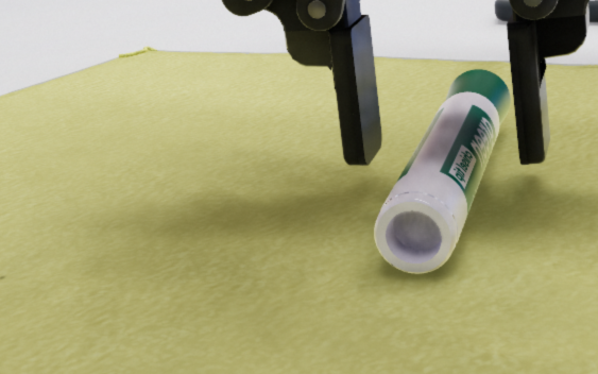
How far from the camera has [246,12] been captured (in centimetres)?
30.0

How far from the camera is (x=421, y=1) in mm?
600

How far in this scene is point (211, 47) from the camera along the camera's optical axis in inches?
21.56

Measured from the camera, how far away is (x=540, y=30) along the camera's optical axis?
0.939ft

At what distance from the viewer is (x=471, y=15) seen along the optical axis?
0.55 metres

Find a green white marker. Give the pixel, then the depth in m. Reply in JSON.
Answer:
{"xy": [457, 134], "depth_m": 0.293}

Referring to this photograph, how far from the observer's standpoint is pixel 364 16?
0.31 meters

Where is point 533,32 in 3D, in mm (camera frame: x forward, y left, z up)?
(286, -59, 39)

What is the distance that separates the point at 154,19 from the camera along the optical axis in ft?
2.10

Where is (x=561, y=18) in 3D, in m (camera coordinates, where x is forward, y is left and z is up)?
(0.284, -0.065, 0.042)

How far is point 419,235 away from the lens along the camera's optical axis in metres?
0.26
